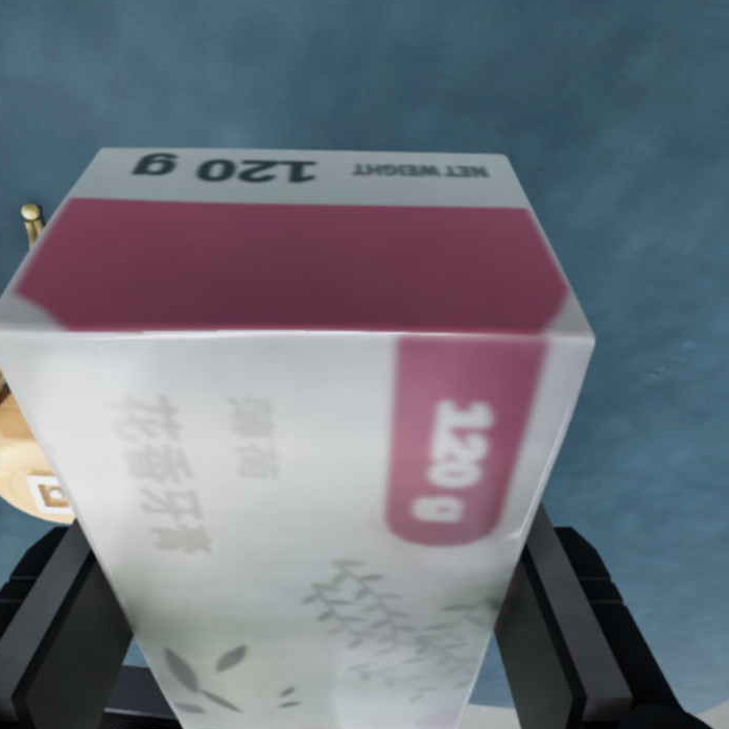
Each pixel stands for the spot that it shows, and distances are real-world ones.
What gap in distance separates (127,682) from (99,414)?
597 millimetres

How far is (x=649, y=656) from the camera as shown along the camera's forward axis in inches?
2.98

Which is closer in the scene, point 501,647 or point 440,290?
point 440,290

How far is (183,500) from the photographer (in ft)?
0.236

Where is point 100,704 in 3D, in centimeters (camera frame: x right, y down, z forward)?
(-3.8, 4.8, 8.4)

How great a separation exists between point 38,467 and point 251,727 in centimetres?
16.4

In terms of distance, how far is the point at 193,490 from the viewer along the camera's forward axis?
7.1 cm

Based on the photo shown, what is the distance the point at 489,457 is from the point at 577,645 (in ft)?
0.087

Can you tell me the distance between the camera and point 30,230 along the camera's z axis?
0.201m

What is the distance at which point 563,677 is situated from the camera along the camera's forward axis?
0.069m

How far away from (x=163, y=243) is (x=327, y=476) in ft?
0.107

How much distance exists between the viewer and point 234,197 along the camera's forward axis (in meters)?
0.074

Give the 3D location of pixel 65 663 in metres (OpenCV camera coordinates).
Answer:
(-0.037, 0.037, 0.074)

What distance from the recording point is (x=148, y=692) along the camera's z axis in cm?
54.8

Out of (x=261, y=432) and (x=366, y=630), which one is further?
(x=366, y=630)

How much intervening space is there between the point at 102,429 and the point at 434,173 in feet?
0.177

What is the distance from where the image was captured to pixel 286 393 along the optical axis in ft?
0.197

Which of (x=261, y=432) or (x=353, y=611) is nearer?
(x=261, y=432)

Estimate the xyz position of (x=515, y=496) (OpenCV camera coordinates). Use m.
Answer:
(0.018, 0.016, 0.071)

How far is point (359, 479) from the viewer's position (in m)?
0.070

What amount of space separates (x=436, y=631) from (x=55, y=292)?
77mm
